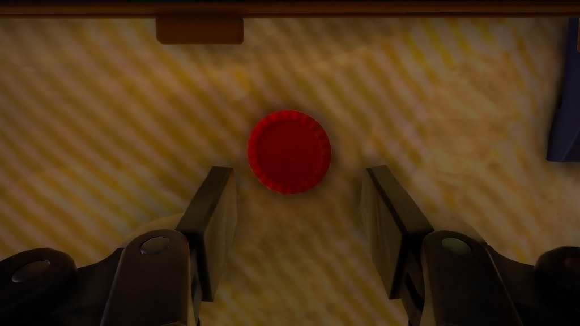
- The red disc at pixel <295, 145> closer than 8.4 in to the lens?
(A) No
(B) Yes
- B
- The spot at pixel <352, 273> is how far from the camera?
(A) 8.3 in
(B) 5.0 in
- B
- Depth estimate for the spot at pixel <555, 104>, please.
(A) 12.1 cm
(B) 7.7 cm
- A
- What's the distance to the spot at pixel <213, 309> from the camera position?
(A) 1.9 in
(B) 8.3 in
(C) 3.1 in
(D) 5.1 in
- D
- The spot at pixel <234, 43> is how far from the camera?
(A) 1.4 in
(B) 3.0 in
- B
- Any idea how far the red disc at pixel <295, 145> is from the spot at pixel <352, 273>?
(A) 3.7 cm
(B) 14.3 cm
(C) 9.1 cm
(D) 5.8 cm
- D
